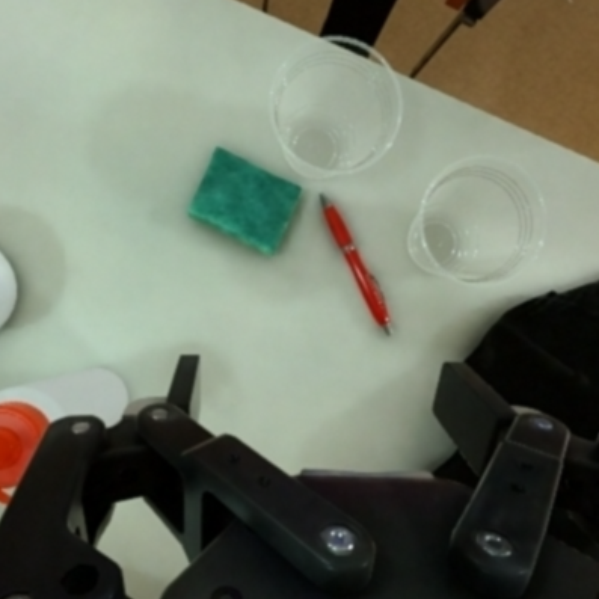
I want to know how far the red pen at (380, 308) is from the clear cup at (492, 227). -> 110 millimetres
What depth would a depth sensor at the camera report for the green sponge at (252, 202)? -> The depth is 375 millimetres.
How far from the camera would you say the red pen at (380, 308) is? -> The red pen at (380, 308) sits about 395 millimetres away.
